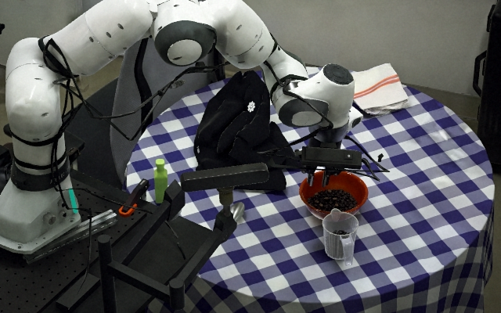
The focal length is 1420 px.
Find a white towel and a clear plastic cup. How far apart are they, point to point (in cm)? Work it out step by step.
White towel: pixel (375, 81), depth ≈ 377.7 cm
Clear plastic cup: pixel (337, 248), depth ≈ 325.2 cm
Gap across the image ≈ 43.1 cm
Depth gap = 377.7 - 325.2 = 52.5 cm
Total distance = √(gap across the image² + depth gap²) = √(43.1² + 52.5²) = 67.9 cm
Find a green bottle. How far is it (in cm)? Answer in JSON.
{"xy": [163, 182], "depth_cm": 339.9}
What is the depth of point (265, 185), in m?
3.469
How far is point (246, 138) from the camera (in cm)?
350.3
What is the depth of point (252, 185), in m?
3.472
